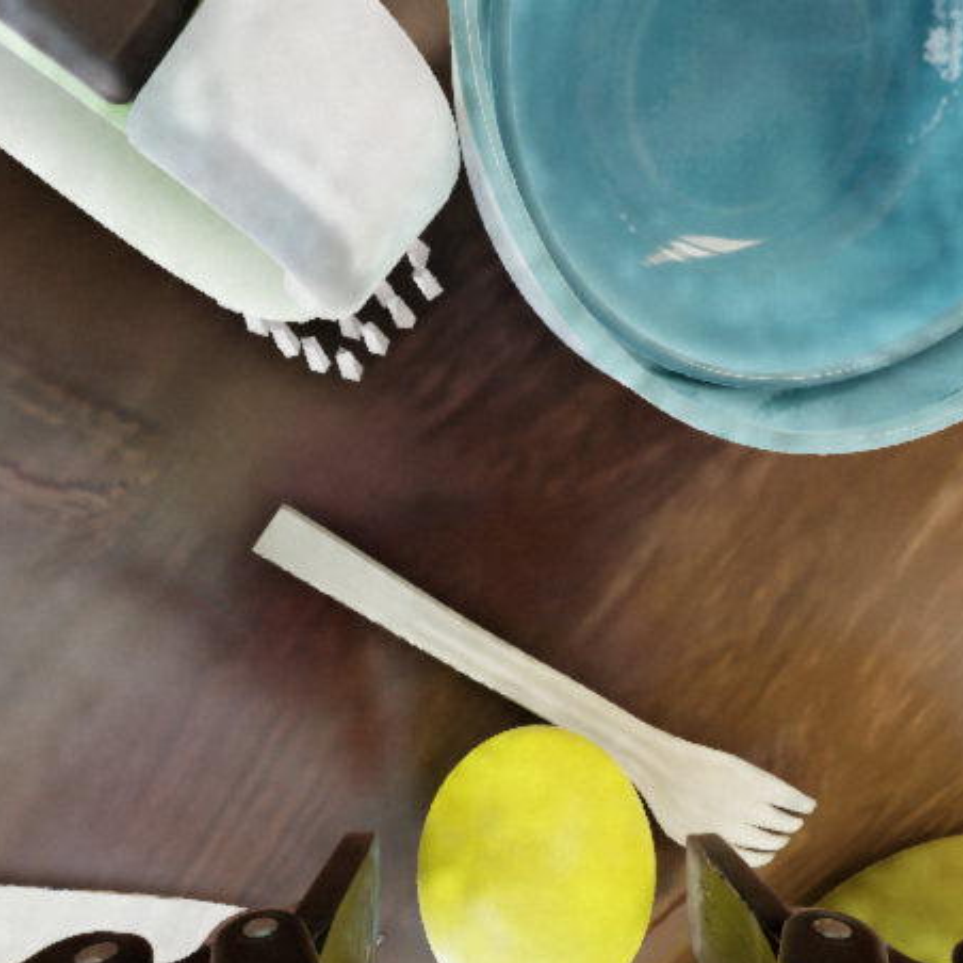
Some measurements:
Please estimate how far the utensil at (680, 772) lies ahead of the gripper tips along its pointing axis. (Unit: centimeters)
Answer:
approximately 1.2 cm
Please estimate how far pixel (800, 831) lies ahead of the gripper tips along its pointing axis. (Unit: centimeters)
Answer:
approximately 4.2 cm
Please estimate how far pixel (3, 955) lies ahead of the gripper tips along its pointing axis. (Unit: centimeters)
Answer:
approximately 0.5 cm
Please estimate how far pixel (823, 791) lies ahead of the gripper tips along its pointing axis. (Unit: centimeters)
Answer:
approximately 3.8 cm
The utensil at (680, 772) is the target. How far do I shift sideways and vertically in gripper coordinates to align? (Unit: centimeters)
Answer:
right 3.4 cm and up 1.6 cm
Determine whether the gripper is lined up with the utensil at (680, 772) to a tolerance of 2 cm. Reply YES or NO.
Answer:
NO
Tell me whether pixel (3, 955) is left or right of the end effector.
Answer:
left
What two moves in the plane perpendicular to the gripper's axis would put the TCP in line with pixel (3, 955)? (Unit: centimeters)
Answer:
left 11.1 cm and down 2.0 cm
